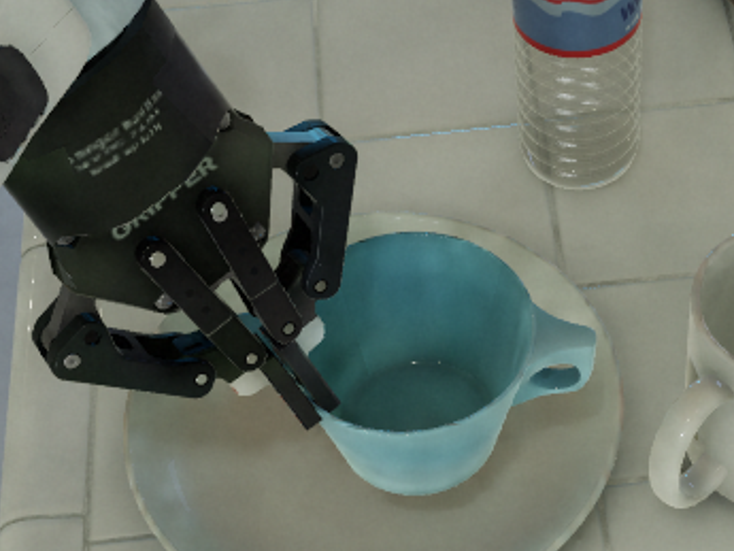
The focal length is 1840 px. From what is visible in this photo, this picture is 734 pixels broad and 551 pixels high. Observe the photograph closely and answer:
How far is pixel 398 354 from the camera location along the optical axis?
0.763 metres

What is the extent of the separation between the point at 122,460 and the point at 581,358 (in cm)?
24.7

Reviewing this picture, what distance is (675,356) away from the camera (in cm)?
84.4

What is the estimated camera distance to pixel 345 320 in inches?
29.22

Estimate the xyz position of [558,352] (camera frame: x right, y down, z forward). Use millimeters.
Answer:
(72, 29, 687)

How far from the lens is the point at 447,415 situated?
747 mm

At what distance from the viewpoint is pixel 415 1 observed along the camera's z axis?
1011 millimetres

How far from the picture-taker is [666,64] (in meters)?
0.962

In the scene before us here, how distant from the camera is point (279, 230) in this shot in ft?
3.006

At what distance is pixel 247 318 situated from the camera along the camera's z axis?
0.710 meters

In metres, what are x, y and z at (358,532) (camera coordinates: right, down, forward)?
(-0.004, 0.111, 0.795)

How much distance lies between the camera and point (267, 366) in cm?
66.3

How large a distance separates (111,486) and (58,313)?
0.711 feet

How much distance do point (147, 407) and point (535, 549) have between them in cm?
18.6

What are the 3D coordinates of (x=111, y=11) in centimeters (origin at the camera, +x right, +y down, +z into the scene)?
(-7.5, -7.8, 55.4)

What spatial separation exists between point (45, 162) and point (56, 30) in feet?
0.175
